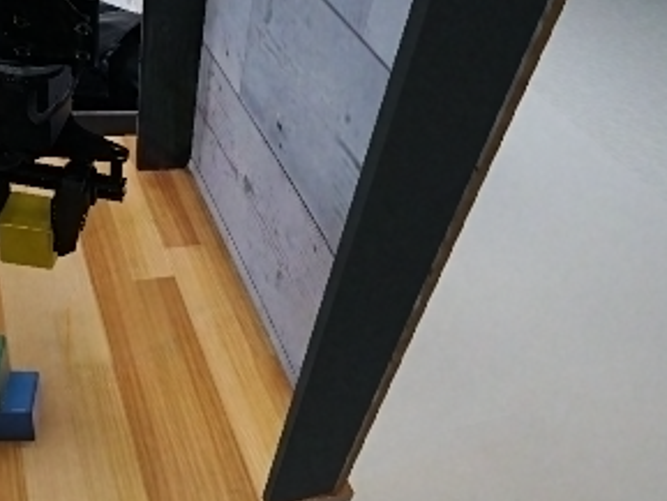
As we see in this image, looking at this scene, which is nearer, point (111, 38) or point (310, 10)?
point (310, 10)

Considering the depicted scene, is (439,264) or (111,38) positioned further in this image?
(111,38)

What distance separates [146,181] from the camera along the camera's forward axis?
583 millimetres

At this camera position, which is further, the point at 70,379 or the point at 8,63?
the point at 70,379

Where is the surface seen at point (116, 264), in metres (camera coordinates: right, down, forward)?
(-0.164, 0.010, 0.496)

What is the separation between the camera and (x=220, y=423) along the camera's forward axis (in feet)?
1.346

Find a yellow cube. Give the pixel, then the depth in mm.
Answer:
[24, 229], 349 mm

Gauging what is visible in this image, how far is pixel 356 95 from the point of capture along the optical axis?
32.8cm

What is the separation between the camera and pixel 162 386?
1.382ft

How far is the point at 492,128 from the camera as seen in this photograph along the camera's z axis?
0.788ft

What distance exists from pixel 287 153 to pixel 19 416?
21.6cm

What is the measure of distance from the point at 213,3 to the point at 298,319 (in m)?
0.251

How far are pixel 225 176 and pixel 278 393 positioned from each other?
18.2 cm

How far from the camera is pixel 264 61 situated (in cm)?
42.9

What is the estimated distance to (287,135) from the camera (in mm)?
409

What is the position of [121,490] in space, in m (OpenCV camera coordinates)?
(-0.119, 0.134, 0.361)

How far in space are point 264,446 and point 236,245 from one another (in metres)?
0.171

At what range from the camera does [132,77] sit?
2.567 ft
